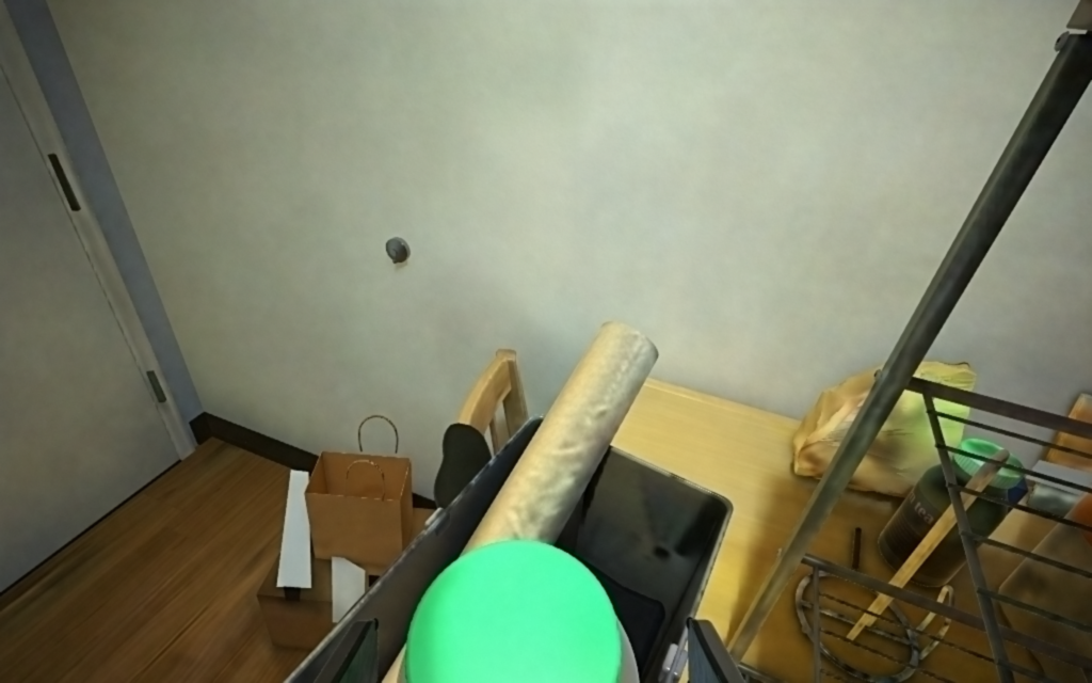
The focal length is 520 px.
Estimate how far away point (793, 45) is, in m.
0.68
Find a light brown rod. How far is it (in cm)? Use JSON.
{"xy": [947, 518], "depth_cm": 48.0}
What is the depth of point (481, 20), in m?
0.80
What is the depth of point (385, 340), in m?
1.25
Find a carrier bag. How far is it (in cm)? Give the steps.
Pixel: (376, 507)
Edge pixels: (354, 562), (362, 454)
Apparent span = √((362 - 354)² + (562 - 454)²) = 108 px
Physical span ≈ 25.3 cm
Depth = focal length × physical span / apparent span = 520 × 25.3 / 108 = 121.8 cm
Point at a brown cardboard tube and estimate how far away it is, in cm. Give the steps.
Pixel: (551, 486)
Edge pixels: (534, 436), (593, 473)
Apparent span = √((593 - 534)² + (473 - 436)²) = 70 px
Physical span ≈ 4.3 cm
Depth = focal length × physical span / apparent span = 520 × 4.3 / 70 = 31.9 cm
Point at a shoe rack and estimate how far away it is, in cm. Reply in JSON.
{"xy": [1073, 51], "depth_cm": 23.4}
